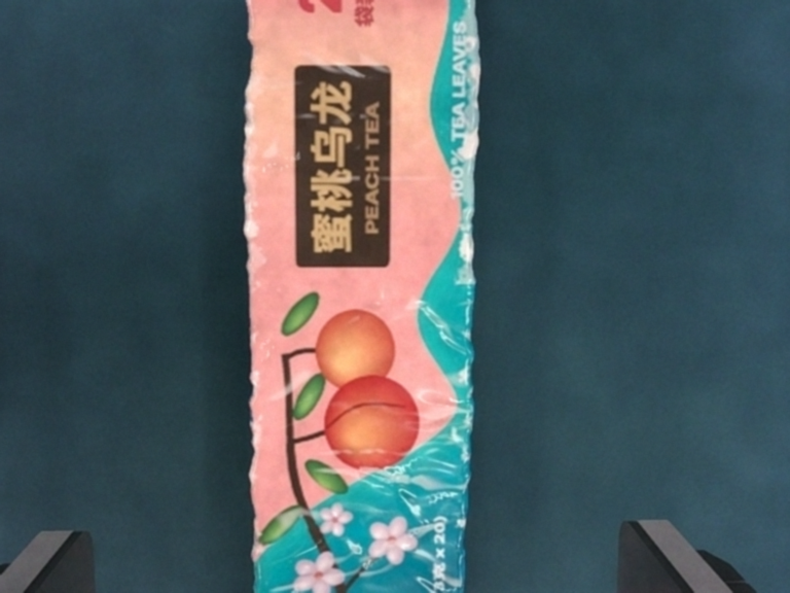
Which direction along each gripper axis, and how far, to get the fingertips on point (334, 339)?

6 mm left, 27 mm up, 63 mm forward

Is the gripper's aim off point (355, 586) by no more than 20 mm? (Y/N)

N

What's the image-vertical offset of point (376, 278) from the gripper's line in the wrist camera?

42 mm up

